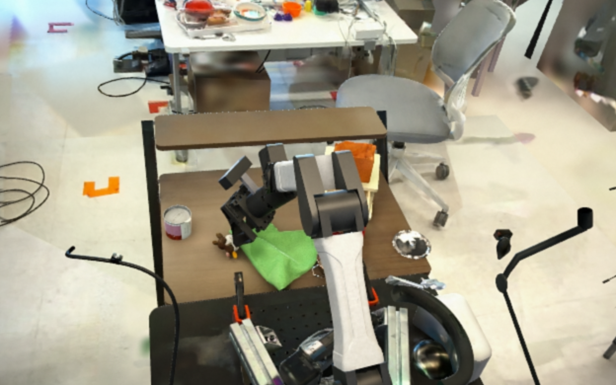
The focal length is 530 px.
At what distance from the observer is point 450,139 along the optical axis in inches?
88.71

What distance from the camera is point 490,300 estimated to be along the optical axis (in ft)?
7.112

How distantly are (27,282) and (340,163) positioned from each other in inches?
65.15

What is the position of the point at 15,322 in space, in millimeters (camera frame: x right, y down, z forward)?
(-1020, 452, 1867)

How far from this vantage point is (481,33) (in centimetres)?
217.7

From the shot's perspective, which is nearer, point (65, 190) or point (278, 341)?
point (278, 341)

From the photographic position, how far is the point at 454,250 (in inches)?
93.11

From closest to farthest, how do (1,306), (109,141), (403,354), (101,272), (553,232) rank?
(403,354), (1,306), (101,272), (553,232), (109,141)

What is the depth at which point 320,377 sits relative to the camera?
0.911 m

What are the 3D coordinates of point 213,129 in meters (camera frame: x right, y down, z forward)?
(-0.252, -0.167, 1.428)

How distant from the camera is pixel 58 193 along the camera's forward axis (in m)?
2.368

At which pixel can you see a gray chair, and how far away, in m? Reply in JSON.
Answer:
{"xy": [480, 30], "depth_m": 2.187}

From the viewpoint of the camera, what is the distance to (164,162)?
2611mm

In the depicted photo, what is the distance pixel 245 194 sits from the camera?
1149 mm

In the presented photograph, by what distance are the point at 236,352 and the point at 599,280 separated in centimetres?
192.7

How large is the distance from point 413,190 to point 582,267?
0.829 m

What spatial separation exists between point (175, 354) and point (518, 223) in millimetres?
2136

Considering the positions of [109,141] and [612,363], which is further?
[109,141]
